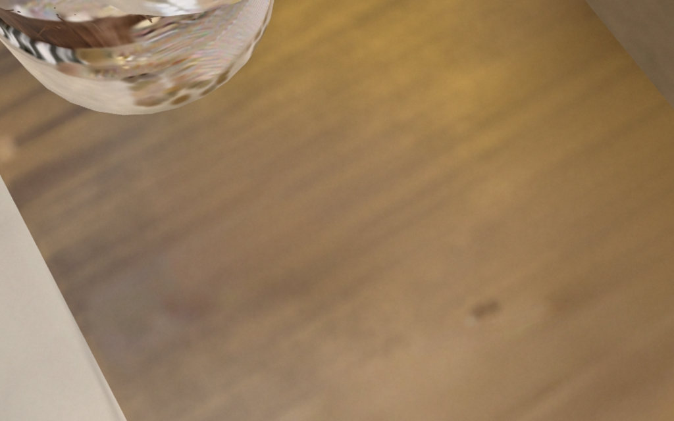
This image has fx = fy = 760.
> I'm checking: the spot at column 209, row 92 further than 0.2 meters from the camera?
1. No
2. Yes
2
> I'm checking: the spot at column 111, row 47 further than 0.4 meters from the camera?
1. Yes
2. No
2
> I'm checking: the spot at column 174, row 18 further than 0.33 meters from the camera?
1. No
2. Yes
1
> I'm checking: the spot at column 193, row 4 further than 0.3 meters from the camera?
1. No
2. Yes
1
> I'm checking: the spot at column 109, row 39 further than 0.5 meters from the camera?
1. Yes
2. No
2
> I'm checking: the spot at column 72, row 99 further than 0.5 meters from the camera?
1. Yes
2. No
2
